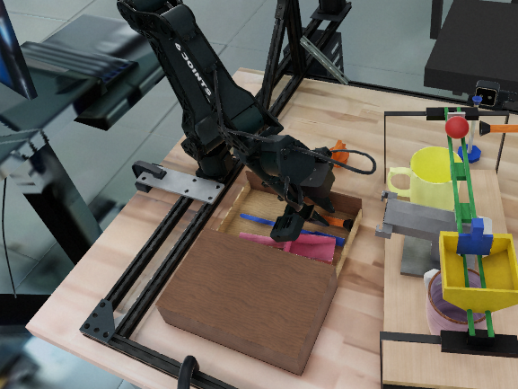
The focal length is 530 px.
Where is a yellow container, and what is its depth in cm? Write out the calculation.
Pixel: (508, 292)
Endpoints: (439, 247), (514, 246)
Size in the image = √((514 - 439)² + (247 - 246)²) = 75 px
Real size ≈ 8.5 cm
Depth = focal length × real size / size in the image = 530 × 8.5 / 75 = 60.1 cm
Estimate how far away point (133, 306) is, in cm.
87.5
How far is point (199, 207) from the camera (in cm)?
104.1
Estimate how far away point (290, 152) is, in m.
0.779
